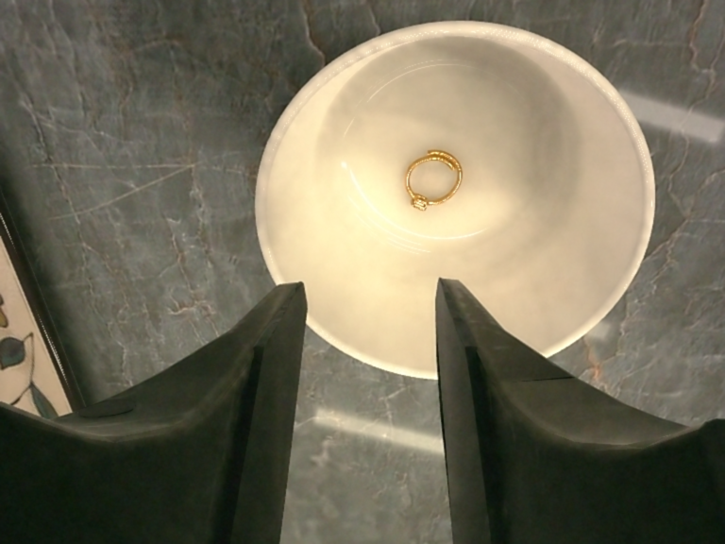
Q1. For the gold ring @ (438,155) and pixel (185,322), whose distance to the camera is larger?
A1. Pixel (185,322)

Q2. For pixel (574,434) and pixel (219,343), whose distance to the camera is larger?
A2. Pixel (219,343)

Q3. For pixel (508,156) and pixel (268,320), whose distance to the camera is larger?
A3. Pixel (508,156)

